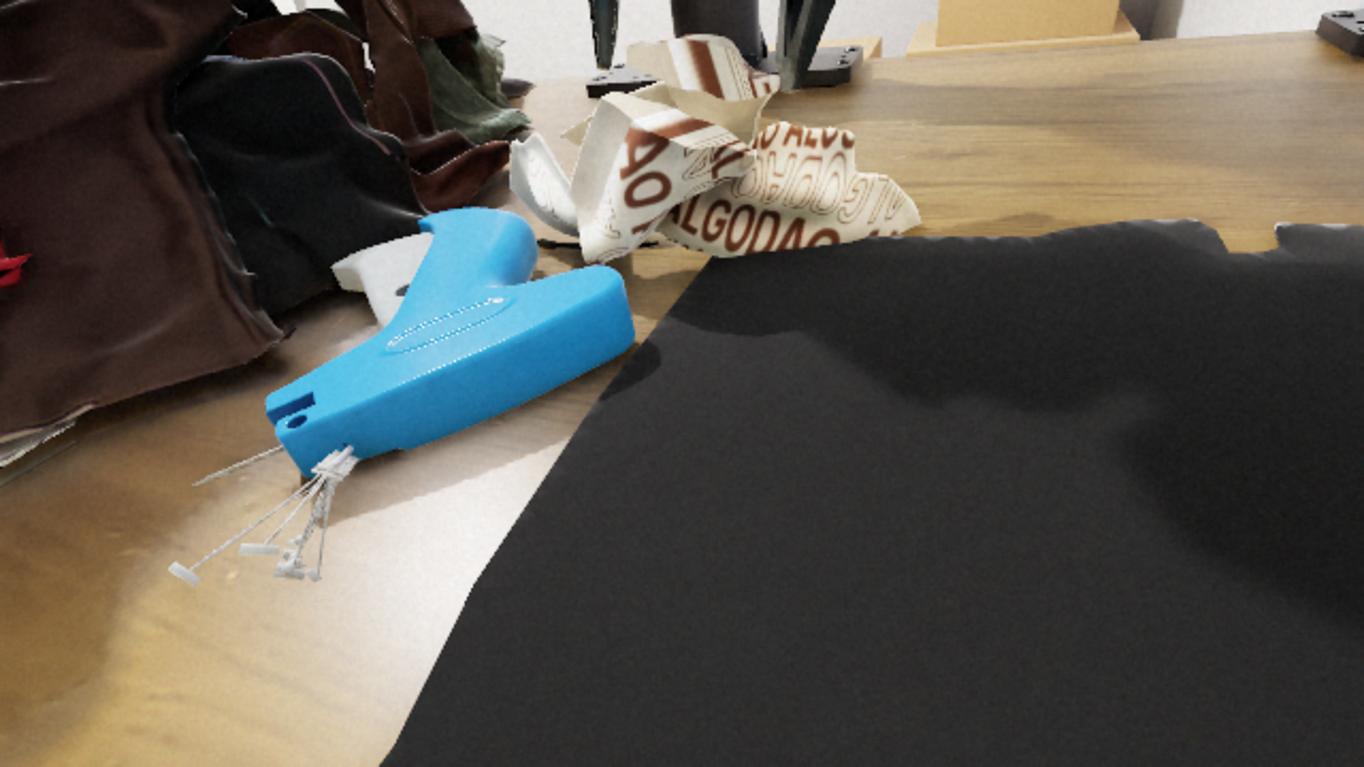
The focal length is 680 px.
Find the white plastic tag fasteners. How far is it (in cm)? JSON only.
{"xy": [295, 561], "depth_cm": 15.8}
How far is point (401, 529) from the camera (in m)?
0.17
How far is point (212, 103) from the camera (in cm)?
29.0
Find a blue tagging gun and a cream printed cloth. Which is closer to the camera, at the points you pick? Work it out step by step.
Blue tagging gun: pixel (489, 333), depth: about 19.4 cm
Cream printed cloth: pixel (791, 188), depth: about 24.1 cm
Compare the depths: 19.4 < 24.1
Closer: blue tagging gun
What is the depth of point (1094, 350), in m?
0.18
